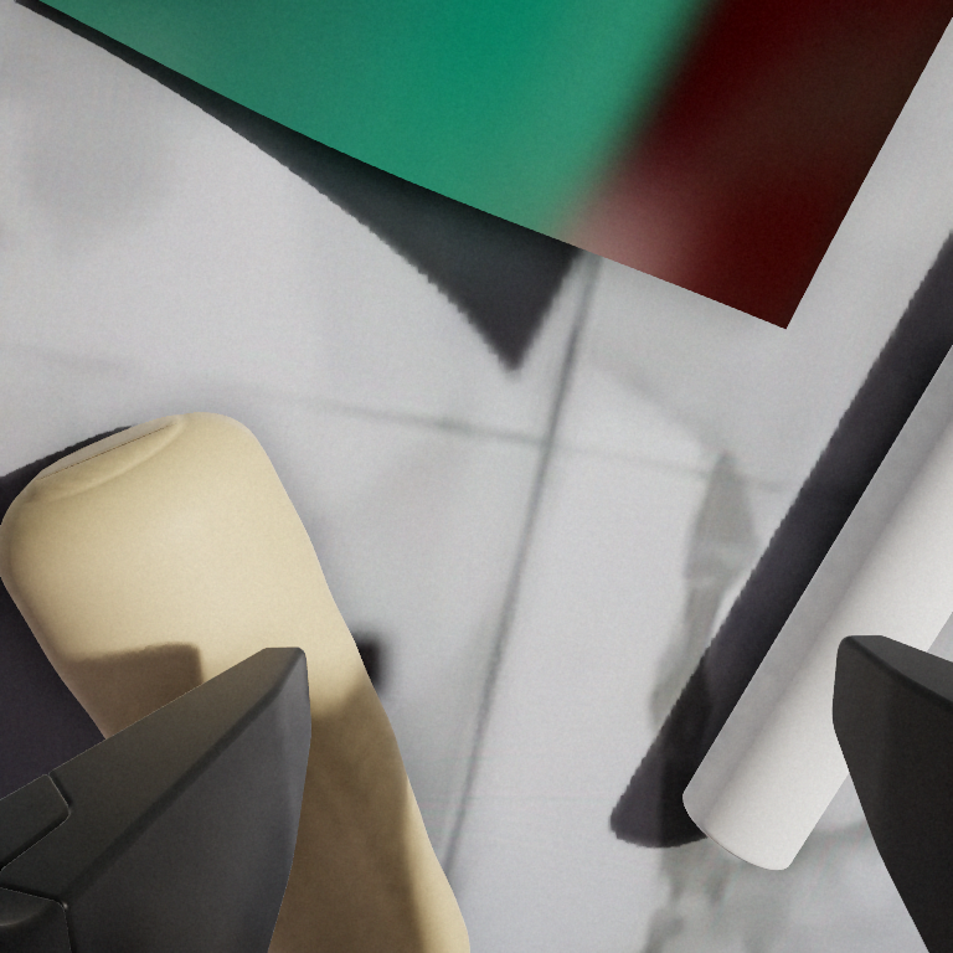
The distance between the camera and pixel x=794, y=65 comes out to 12.0 cm.
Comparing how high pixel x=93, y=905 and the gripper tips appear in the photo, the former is lower.
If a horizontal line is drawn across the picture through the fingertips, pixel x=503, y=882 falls below it.
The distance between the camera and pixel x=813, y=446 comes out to 16.6 cm.
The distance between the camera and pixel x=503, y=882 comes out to 18.4 cm.
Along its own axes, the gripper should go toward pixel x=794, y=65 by 2.7 cm to the right and 6.3 cm up.
